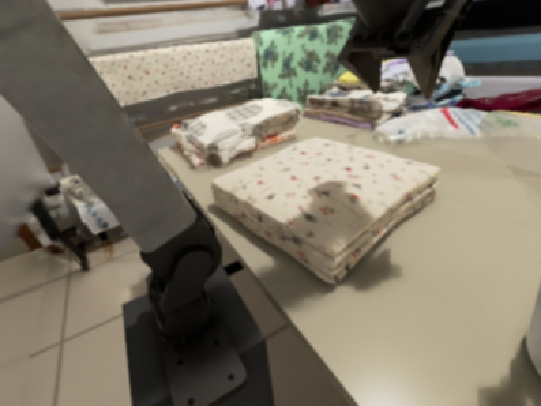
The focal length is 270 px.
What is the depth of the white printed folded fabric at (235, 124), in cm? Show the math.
Actual span ≈ 33.4 cm
Edges: (191, 137), (299, 106)
Apparent span = sqrt((299 - 191)^2 + (137 - 106)^2) = 112 px
Depth = focal length * actual span / apparent span = 270 * 33.4 / 112 = 80.5 cm
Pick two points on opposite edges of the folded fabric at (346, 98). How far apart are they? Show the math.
Actual span ≈ 34.5 cm
Edges: (308, 96), (407, 102)
Apparent span = sqrt((407 - 308)^2 + (102 - 96)^2) = 99 px
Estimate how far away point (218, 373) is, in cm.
26.5
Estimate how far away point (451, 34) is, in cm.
28.9
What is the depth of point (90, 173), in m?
0.198
